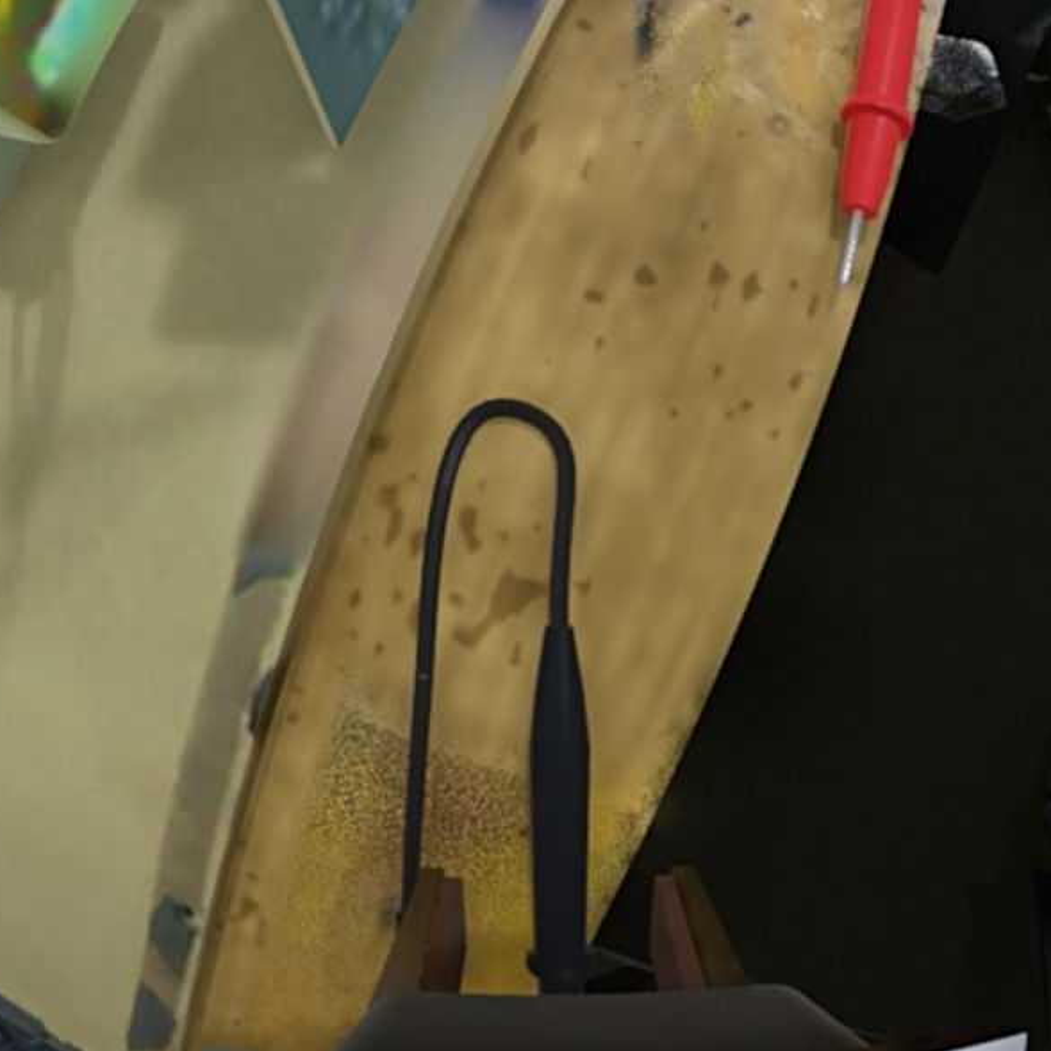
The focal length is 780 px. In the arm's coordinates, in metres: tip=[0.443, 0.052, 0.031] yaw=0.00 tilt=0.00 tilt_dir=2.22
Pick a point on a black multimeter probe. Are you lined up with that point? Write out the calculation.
Black multimeter probe: at (564, 973)
Spot straight below the gripper: (557, 864)
Offset right in the image ≈ 0.002 m
Offset up in the image ≈ -0.025 m
Image right, in the arm's axes = (cos(yaw), sin(yaw)) = (cos(0.00), sin(0.00)) = (1.000, 0.000)
Image up, in the arm's axes = (-sin(yaw), cos(yaw)) = (0.000, 1.000)
Move = offset right · image right + offset up · image up = 0.002 · (1.000, 0.000) + (-0.025) · (0.000, 1.000) = (0.002, -0.025) m
Goal = tip + move = (0.443, 0.052) + (0.002, -0.025) = (0.445, 0.027) m
Length of the move = √(0.002² + (-0.025)²) = 0.025 m
Lined up (within 0.02 m)? 0.025 ≥ 0.02, so no
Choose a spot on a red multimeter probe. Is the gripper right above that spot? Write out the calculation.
Red multimeter probe: at (900, 8)
Spot straight below the gripper: (557, 864)
Offset right in the image ≈ 0.066 m
Offset up in the image ≈ 0.165 m
Image right, in the arm's axes = (cos(yaw), sin(yaw)) = (cos(0.00), sin(0.00)) = (1.000, 0.000)
Image up, in the arm's axes = (-sin(yaw), cos(yaw)) = (0.000, 1.000)
Move = offset right · image right + offset up · image up = 0.066 · (1.000, 0.000) + 0.165 · (0.000, 1.000) = (0.066, 0.165) m
Goal = tip + move = (0.443, 0.052) + (0.066, 0.165) = (0.509, 0.217) m
Length of the move = √(0.066² + 0.165²) = 0.178 m
Lined up (within 0.02 m)? 0.178 ≥ 0.02, so no
